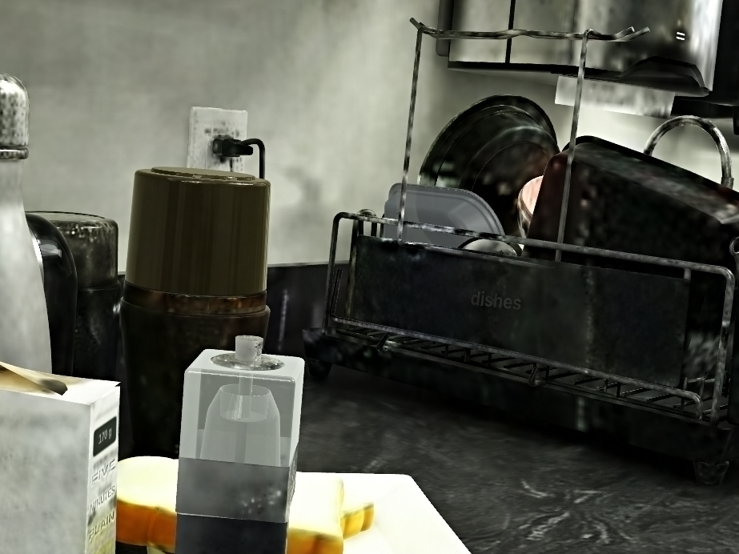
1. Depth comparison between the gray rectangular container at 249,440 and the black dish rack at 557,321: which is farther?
black dish rack
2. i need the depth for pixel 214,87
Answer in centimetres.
113.7
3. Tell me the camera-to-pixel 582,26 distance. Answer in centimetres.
126.3
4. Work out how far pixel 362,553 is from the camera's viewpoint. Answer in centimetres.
70.2
